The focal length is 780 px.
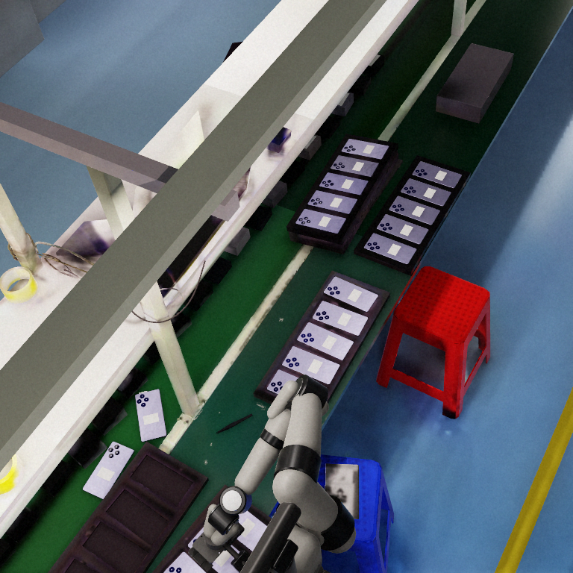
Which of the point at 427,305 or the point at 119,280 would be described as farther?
the point at 427,305

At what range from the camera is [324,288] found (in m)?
2.489

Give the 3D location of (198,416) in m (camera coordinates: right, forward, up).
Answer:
(-0.258, 2.272, -0.380)

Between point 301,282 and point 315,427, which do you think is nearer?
point 315,427

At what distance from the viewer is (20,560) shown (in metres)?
2.063

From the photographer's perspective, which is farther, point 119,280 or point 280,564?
point 280,564

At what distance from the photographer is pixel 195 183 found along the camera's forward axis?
4.368 feet

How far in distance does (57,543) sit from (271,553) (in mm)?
940

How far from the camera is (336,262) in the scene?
2573 millimetres

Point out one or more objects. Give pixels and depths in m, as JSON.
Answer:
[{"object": "blue stool", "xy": [374, 495], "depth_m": 2.372}, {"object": "red stool", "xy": [434, 307], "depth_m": 2.821}, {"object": "rectangular slab", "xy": [309, 314], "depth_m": 2.432}, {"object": "upright post", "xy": [166, 342], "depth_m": 1.944}]

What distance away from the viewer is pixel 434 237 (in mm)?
2605

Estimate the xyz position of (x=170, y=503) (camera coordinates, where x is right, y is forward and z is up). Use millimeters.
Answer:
(-312, 2095, -585)

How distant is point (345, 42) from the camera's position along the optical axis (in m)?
1.553

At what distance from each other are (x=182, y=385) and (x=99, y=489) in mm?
380

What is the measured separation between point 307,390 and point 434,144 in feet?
4.806

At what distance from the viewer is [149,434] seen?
2245 mm

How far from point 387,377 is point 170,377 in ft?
4.056

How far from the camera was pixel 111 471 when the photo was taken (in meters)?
2.184
